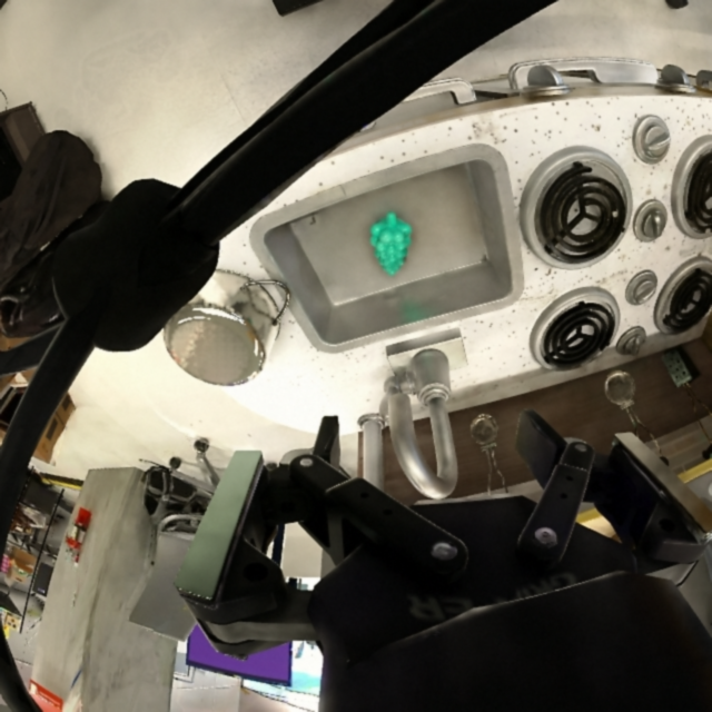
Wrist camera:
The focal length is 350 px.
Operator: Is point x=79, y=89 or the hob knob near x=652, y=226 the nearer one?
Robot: hob knob near x=652, y=226
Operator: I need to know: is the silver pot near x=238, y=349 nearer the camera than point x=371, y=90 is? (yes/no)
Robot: no
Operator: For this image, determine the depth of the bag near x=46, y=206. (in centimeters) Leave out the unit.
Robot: 52.3
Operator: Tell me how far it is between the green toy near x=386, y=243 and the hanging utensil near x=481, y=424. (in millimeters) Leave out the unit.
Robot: 245
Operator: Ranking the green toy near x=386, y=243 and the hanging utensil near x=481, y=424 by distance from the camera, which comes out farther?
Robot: hanging utensil
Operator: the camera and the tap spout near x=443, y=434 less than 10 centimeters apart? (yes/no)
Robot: no
